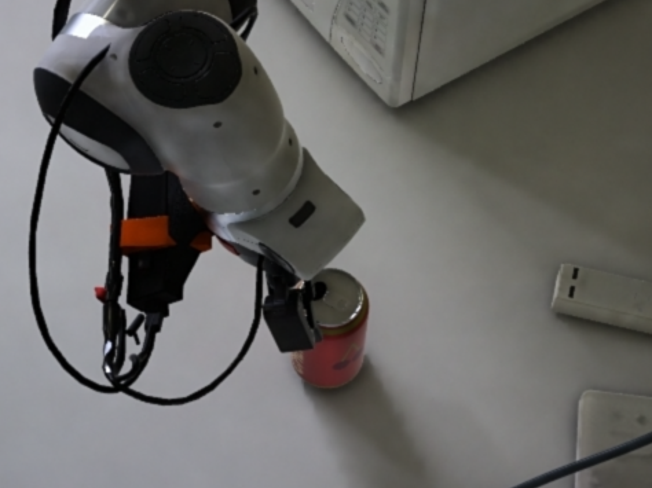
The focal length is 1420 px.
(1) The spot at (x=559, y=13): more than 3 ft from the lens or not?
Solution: Yes
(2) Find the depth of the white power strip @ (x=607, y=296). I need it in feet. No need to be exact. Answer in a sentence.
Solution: The white power strip @ (x=607, y=296) lies at roughly 4 ft from the camera.
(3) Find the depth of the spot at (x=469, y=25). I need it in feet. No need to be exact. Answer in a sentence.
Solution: The spot at (x=469, y=25) appears at a camera distance of 4 ft.
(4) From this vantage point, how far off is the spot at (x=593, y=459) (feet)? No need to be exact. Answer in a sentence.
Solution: The spot at (x=593, y=459) sits 4 ft from the camera.
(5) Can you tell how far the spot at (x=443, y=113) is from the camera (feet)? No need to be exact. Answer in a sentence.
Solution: The distance from the camera to the spot at (x=443, y=113) is 5 ft.
